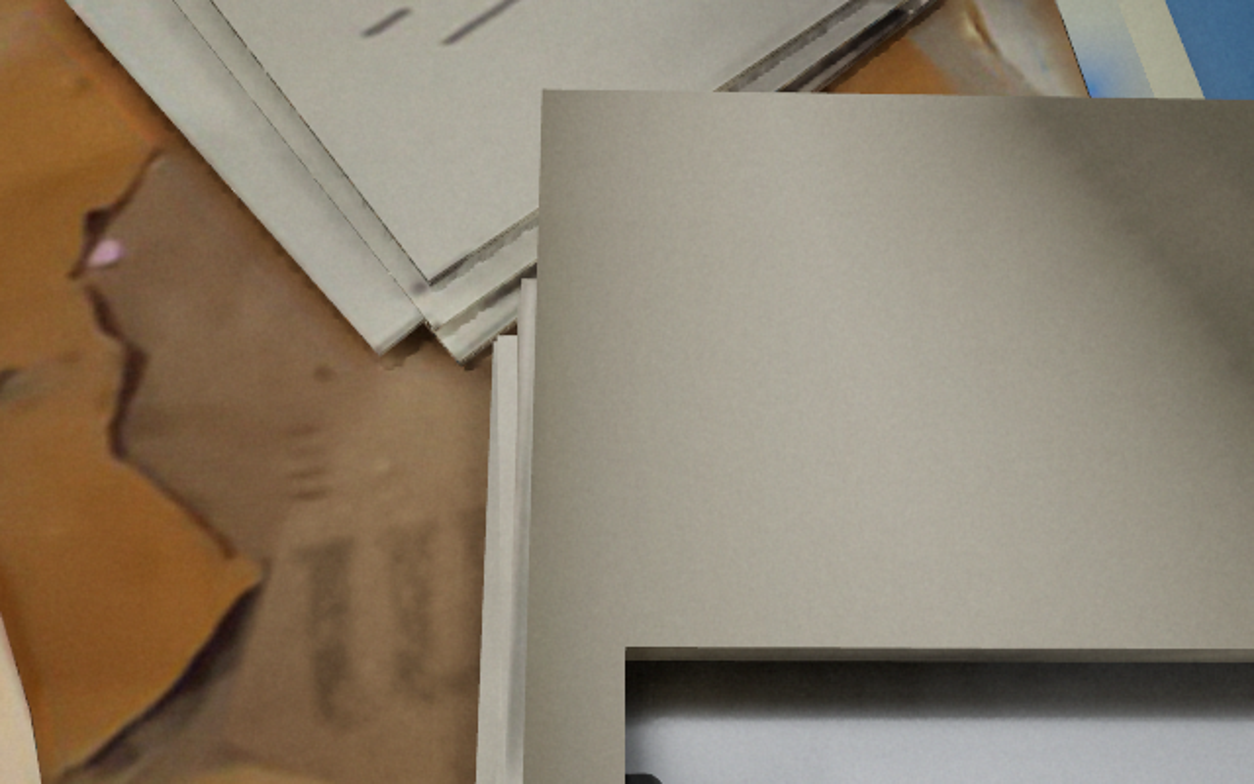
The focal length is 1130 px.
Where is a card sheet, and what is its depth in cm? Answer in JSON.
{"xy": [308, 236], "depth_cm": 24.2}
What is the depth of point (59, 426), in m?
0.23
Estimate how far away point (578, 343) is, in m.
0.12
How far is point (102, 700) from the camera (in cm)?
21.8
